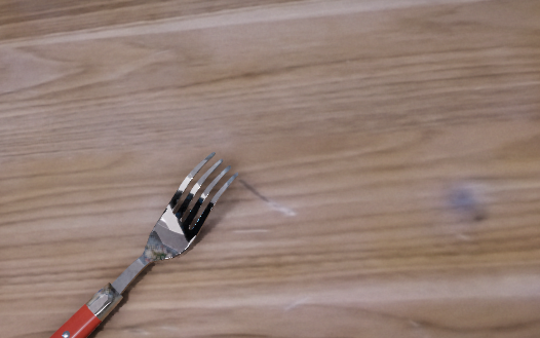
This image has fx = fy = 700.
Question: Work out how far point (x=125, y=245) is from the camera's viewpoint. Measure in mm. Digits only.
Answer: 393

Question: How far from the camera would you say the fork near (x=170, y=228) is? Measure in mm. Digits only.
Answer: 389

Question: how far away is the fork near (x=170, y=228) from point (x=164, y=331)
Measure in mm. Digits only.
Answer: 56

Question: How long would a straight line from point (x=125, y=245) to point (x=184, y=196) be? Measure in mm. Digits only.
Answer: 42

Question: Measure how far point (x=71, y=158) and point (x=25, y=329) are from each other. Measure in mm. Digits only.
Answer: 101

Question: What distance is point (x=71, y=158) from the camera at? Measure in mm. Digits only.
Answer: 418

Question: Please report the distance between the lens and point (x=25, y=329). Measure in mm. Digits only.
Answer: 384

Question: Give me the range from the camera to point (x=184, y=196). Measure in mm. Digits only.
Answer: 398

